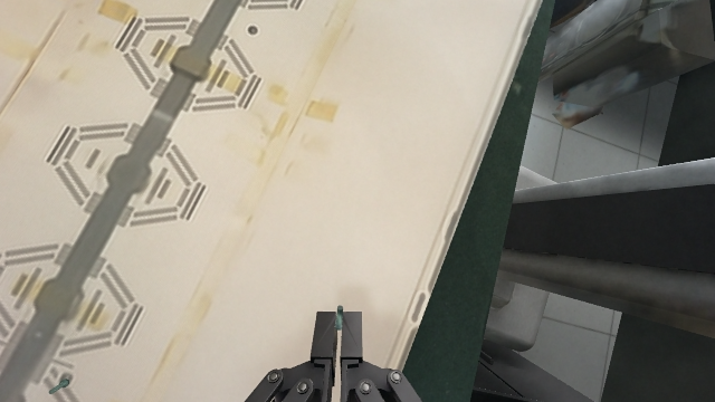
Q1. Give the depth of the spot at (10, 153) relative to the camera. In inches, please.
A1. 6.9 inches

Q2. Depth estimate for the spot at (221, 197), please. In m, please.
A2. 0.193 metres

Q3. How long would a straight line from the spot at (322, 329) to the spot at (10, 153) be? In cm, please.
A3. 22.2 centimetres

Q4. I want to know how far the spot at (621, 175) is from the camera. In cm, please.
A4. 38.2 centimetres

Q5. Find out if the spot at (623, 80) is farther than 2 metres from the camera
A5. no

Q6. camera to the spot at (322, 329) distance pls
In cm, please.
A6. 10.8 centimetres

